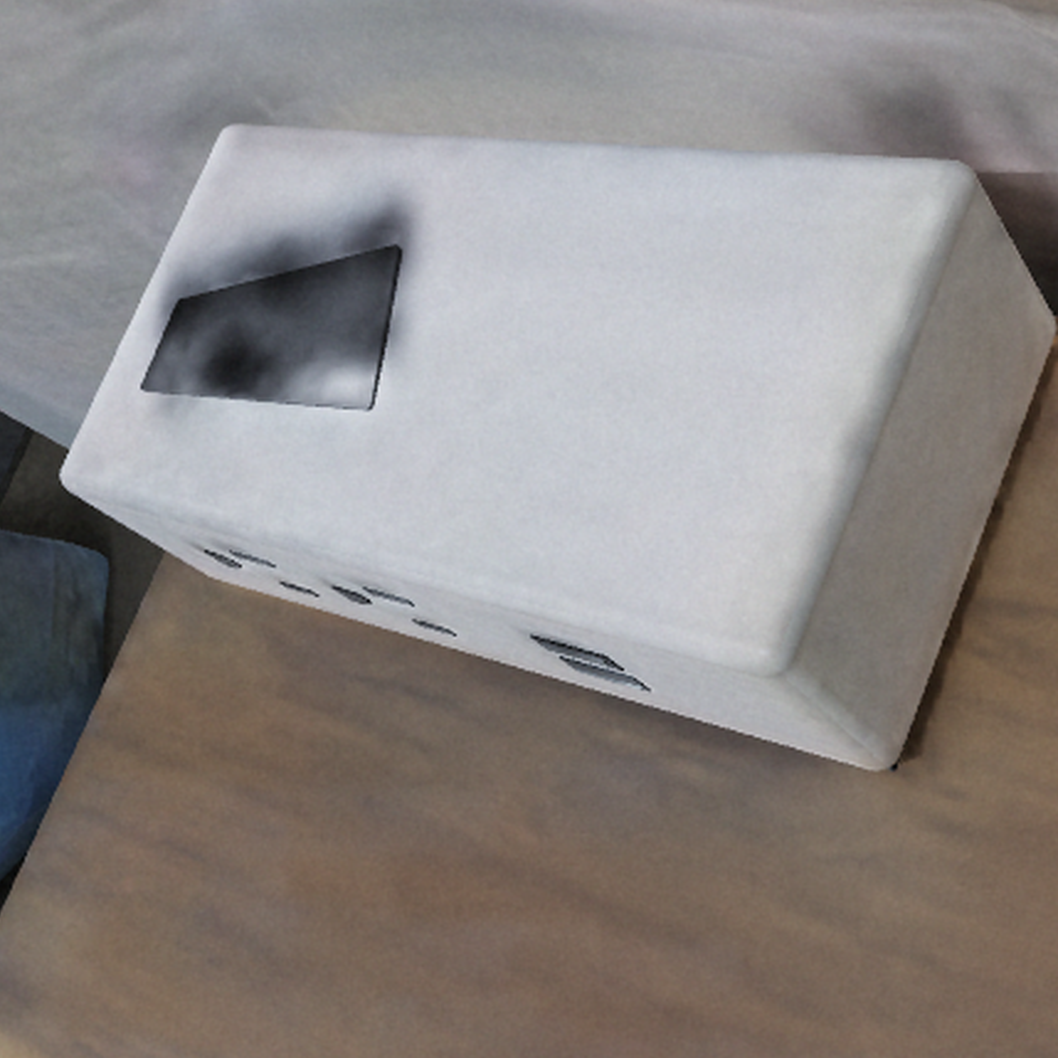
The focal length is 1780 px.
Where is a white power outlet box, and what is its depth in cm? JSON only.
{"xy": [787, 420], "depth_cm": 22.2}
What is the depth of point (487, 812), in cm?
28.2
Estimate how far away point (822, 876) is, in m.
0.247
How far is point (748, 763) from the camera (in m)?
0.260
